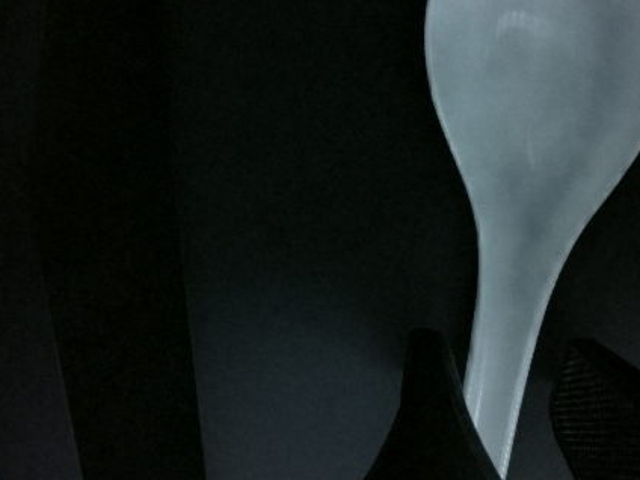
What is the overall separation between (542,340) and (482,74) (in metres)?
0.065

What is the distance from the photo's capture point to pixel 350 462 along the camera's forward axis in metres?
0.138

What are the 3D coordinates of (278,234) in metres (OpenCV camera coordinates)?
(-0.010, -0.001, 0.119)

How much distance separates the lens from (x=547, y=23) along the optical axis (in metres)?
0.093

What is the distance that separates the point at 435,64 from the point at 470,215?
0.118ft

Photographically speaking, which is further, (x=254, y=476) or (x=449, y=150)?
(x=254, y=476)

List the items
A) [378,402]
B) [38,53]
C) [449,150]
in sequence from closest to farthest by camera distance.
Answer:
1. [38,53]
2. [449,150]
3. [378,402]

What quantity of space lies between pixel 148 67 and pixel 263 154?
0.029 meters

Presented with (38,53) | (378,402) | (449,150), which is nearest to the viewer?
(38,53)

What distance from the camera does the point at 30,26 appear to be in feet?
0.293

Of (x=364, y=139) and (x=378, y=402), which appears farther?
(x=378, y=402)

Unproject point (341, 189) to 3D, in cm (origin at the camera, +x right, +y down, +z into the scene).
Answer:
(0.5, -1.1, 11.5)

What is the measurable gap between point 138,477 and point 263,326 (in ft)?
0.150

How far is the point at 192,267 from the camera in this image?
122mm

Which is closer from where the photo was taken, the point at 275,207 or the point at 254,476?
the point at 275,207

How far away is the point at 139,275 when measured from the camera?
113mm

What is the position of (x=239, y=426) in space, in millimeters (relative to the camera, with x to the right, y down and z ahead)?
(-21, 49, 136)

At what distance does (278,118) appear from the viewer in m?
0.111

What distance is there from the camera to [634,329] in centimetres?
12.2

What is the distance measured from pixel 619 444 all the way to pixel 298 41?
9.9cm

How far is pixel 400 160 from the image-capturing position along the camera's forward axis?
112 mm

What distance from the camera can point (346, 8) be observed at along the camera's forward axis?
104 mm

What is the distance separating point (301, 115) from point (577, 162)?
0.187 feet
